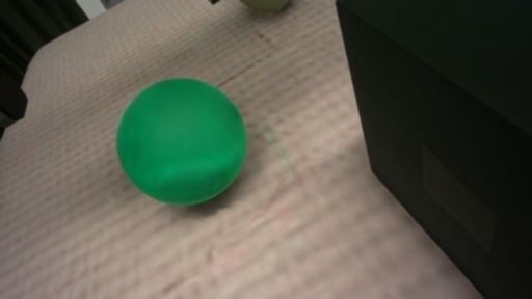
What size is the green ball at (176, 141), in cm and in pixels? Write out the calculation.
Actual span: about 5.7 cm
Edges: (116, 141), (247, 141)
Span in pixels = 247 - 116 = 131 px
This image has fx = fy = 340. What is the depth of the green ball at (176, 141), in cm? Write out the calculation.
Distance from the camera = focal length * actual span / span in pixels = 340 * 5.7 / 131 = 14.8 cm
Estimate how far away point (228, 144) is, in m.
0.148
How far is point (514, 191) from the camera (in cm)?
6.2
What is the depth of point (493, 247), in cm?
8.6
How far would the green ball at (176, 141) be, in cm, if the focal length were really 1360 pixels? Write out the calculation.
Distance from the camera = focal length * actual span / span in pixels = 1360 * 5.7 / 131 = 59.2 cm
